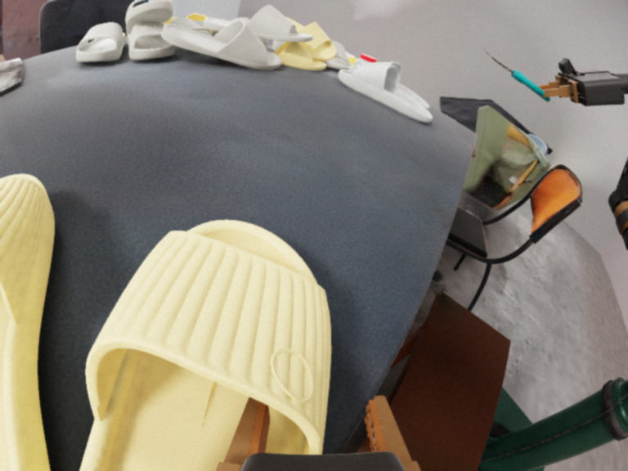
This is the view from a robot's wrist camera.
Input: What is the distance between the camera and the orange chair at (x=561, y=199)? (Unit: cm) Number only.
Output: 89.2
Input: The light grey slipper at (x=365, y=81) is how far from the camera? (Unit: cm) Number only.
Output: 60.7
Input: Find which of the large grey slipper at (x=232, y=43) and the spot at (x=3, y=325) lies farther from the camera.
Output: large grey slipper at (x=232, y=43)
Input: what depth is the spot at (x=252, y=21) at
(Unit: cm) Number only.
Output: 55.2
Input: From where this photo was taken, how far away is the spot at (x=305, y=348)? (Unit: cm) Number only.
Output: 10.9
